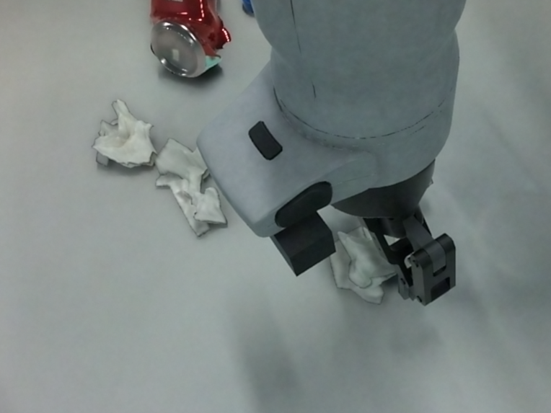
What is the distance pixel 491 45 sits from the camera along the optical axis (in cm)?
57.9

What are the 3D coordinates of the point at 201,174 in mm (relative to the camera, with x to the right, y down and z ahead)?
(-62, -27, 556)

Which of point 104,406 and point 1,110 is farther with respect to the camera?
point 1,110

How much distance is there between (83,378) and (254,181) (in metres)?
0.273

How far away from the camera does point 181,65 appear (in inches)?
23.97

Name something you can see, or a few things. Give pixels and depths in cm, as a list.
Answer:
- crumpled tissue [205,209]: 53.3 cm
- red crushed can [192,40]: 57.5 cm

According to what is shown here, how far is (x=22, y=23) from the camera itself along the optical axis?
0.690 meters

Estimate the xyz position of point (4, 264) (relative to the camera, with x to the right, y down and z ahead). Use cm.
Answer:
(-22.6, 5.0, 55.5)

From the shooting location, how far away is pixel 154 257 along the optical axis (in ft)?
1.751

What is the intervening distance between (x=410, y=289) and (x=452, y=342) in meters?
0.059

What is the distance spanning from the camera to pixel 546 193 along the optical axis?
0.501 m

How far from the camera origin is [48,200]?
0.579m

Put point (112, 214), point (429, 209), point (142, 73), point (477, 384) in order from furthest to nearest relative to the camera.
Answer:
point (142, 73) → point (112, 214) → point (429, 209) → point (477, 384)

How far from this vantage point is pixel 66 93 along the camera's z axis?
0.635m

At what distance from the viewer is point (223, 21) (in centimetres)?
64.6

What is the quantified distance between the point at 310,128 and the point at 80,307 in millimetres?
311

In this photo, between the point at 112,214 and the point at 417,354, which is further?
the point at 112,214

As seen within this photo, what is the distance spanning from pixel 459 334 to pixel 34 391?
324 millimetres
